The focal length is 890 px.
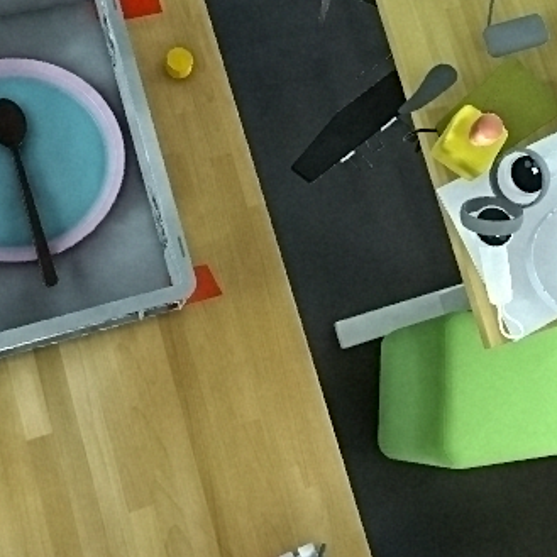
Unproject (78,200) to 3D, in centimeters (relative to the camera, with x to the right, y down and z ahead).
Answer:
(-21.9, -8.7, 100.0)

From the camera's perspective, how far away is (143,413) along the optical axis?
0.99 m

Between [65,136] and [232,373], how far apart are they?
32.4cm

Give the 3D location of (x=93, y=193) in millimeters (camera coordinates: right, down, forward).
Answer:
(-204, -95, 1004)

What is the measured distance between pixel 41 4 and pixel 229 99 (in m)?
0.24

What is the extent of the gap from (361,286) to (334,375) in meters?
0.19

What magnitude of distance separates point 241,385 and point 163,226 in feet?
0.67

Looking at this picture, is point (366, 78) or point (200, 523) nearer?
point (200, 523)

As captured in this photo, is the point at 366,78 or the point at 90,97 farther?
the point at 366,78

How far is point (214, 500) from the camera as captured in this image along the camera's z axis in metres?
0.99

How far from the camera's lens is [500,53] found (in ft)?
3.63

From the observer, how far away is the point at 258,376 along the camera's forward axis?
1016 millimetres

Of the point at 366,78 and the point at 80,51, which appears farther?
the point at 366,78

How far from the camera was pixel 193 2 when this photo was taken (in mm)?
1067

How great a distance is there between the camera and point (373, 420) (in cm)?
180.2

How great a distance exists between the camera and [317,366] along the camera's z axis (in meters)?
1.80

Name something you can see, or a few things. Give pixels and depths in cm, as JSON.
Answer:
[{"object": "dark brown spoon", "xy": [4, 114], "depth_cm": 99.7}]

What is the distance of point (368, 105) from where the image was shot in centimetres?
113.3
